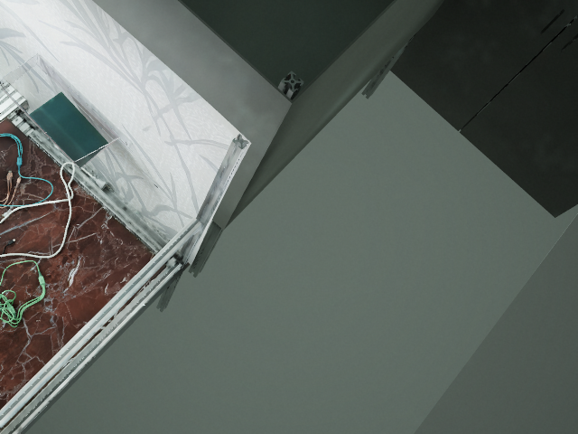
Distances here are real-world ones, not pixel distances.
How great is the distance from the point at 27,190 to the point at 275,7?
1111 mm

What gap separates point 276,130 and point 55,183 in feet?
3.055

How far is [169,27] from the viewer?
2.091m

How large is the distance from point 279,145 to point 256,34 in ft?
2.700

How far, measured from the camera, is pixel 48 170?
2698 mm

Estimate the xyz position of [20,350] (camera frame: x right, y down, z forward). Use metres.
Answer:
(-0.793, 0.393, 2.506)

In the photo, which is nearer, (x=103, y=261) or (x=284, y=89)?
(x=284, y=89)

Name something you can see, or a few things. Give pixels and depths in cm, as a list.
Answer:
- green charging cable (21, 313): 253.5 cm

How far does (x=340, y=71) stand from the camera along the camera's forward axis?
224.3cm

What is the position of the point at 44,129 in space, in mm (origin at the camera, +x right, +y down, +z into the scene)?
(-683, -244, 2373)

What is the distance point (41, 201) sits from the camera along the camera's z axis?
2657 mm

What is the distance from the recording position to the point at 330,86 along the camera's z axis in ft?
7.548

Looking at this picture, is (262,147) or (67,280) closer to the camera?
(262,147)

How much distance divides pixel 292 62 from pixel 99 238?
3.080ft

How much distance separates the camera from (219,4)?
3039 millimetres

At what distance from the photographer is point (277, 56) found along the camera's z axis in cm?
302.8

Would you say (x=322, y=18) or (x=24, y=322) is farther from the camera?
(x=322, y=18)

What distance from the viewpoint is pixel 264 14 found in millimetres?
3069
